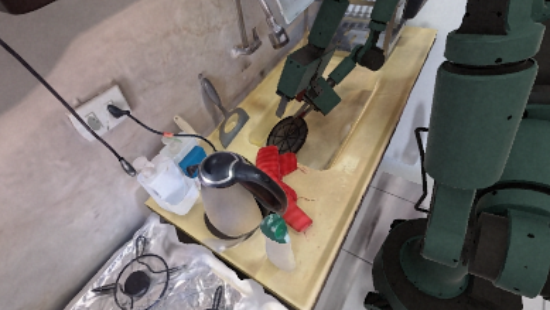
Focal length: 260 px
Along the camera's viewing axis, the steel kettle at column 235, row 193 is 55 centimetres out.
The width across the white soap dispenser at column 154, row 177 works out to 10 centimetres.
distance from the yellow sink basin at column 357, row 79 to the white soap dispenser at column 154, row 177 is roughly 86 centimetres
